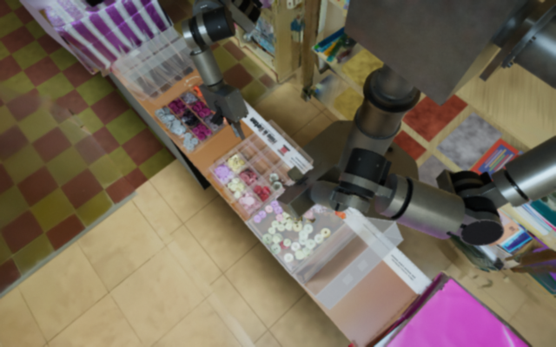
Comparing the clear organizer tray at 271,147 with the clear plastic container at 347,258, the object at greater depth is the clear organizer tray.
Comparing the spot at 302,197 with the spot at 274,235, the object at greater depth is the spot at 274,235.
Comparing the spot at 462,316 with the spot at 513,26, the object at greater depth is the spot at 462,316.
